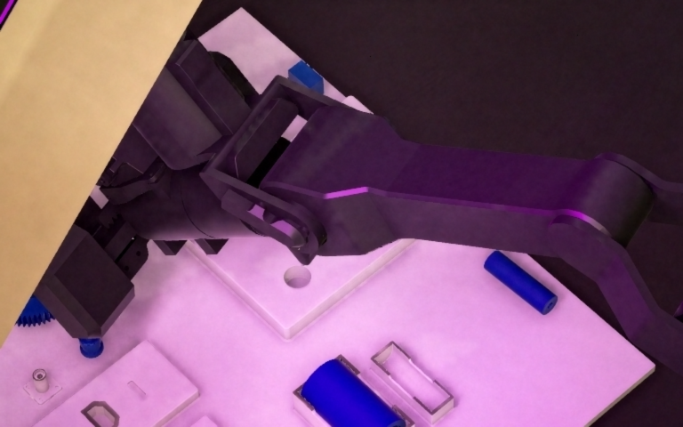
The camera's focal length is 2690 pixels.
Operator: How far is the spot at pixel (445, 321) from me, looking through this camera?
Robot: About 5.4 feet.
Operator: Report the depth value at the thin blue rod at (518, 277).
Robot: About 5.4 feet.
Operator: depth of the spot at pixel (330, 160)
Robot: About 4.6 feet.
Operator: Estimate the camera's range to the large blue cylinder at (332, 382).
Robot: About 5.2 feet.
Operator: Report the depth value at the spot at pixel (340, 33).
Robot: About 5.9 feet.
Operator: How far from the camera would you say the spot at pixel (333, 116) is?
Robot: About 4.7 feet.
